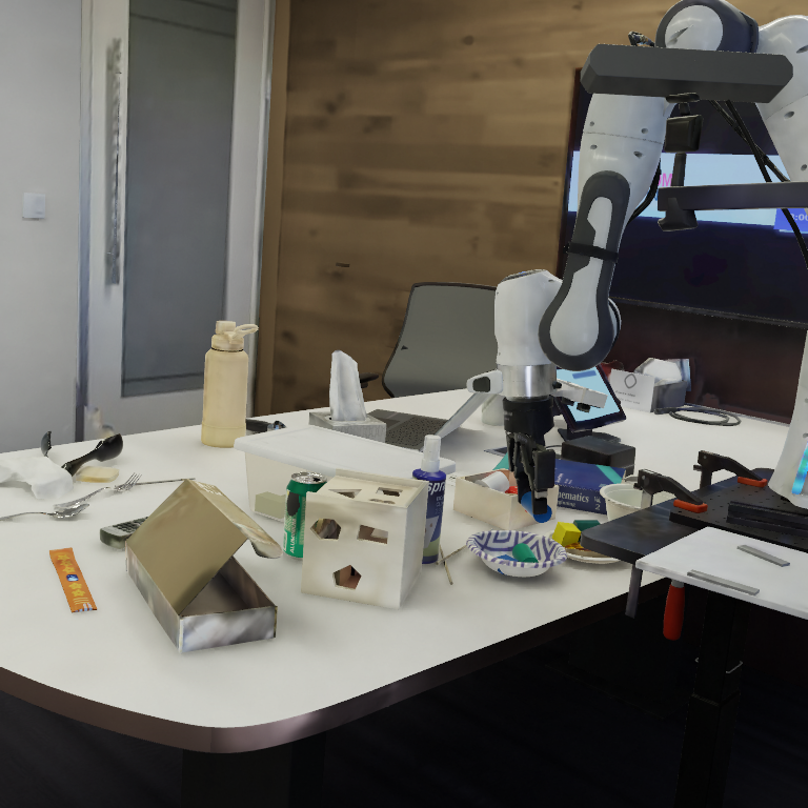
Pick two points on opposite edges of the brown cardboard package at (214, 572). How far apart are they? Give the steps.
Physical size: about 16.5 cm
Endpoints: (163, 629), (258, 525)
Size in pixels = sqrt((258 - 163)^2 + (629 - 525)^2) = 141 px
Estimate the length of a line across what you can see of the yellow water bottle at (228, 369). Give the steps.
Physical size: about 26.6 cm
Endpoints: (219, 448), (234, 322)
Size in pixels = sqrt((234 - 219)^2 + (448 - 322)^2) = 127 px
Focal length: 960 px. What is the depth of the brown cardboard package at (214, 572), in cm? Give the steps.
Distance = focal length * physical size / size in pixels = 960 * 16.5 / 141 = 112.3 cm
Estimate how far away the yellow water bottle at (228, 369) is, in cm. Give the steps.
Distance = focal length * physical size / size in pixels = 960 * 26.6 / 127 = 201.1 cm
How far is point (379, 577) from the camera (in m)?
1.274
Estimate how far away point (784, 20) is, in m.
1.182
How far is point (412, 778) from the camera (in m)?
2.205
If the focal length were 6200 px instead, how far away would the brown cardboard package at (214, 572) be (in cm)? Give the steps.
Distance = focal length * physical size / size in pixels = 6200 * 16.5 / 141 = 725.5 cm
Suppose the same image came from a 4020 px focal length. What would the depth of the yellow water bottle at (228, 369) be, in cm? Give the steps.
Distance = focal length * physical size / size in pixels = 4020 * 26.6 / 127 = 842.0 cm
